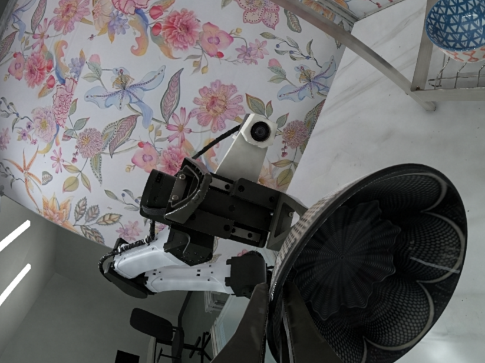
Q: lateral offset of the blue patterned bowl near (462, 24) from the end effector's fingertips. Right 0.270 m
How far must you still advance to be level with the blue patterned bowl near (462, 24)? 0.238 m
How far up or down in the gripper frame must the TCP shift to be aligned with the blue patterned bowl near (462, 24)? Up 0.173 m
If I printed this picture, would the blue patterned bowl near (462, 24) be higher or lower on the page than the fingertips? Higher
